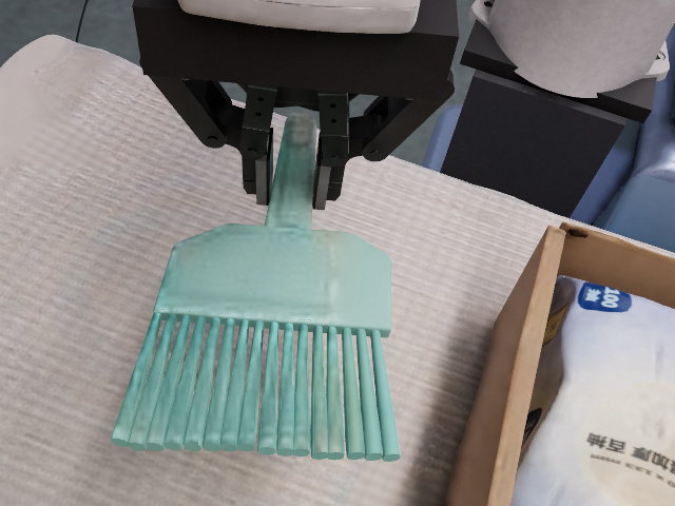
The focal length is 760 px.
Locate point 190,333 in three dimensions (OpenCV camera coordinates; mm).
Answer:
(-98, 54, 507)

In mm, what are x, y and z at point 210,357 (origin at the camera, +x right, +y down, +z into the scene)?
(-56, 46, 335)

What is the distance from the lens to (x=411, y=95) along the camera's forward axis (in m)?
0.231

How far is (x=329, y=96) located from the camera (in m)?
0.316

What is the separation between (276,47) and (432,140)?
3.527ft

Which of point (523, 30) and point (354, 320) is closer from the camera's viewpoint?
point (354, 320)

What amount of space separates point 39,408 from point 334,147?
25.9cm

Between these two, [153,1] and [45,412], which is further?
[45,412]

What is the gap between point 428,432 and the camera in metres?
0.487

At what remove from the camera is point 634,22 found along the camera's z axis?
0.622 meters

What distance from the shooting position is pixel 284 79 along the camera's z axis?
22.8cm

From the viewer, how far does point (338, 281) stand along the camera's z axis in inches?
14.24

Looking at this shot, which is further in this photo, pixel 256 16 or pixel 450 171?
pixel 450 171

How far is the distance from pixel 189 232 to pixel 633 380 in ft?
1.030

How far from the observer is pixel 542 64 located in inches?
25.90

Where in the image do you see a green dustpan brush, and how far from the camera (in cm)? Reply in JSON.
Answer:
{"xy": [324, 276], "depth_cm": 36.3}

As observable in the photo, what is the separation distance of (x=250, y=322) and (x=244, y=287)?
0.017 meters

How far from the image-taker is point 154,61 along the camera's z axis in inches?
8.81
